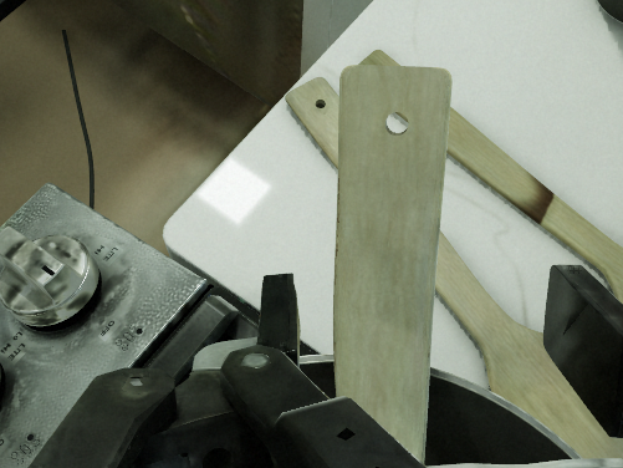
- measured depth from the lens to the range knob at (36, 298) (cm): 37.3
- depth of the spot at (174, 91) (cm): 154.3
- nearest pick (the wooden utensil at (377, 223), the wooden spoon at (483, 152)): wooden utensil
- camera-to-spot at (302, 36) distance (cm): 113.7
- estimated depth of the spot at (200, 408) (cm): 11.7
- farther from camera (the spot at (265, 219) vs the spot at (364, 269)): spot at (265, 219)
